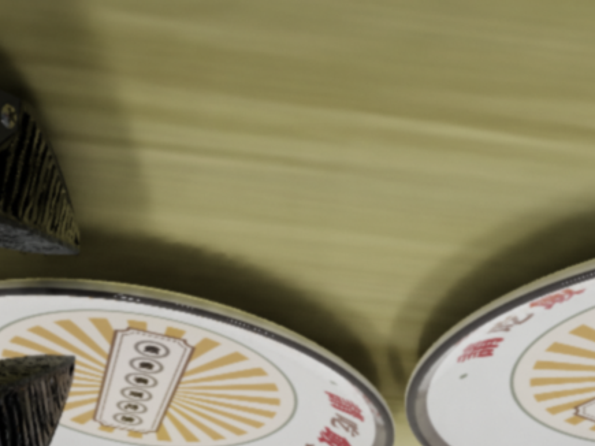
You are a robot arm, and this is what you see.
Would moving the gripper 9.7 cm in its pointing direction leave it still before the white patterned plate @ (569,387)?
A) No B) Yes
A
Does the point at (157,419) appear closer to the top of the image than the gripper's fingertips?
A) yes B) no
B
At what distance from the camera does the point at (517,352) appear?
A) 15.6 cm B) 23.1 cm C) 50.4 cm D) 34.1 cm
B
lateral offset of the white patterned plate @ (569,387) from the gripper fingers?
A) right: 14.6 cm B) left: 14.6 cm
A
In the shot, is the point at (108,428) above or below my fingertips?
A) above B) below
B
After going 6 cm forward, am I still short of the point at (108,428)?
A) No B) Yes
B
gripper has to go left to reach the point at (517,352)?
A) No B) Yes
A
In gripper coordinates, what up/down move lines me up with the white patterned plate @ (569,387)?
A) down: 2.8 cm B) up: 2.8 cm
A
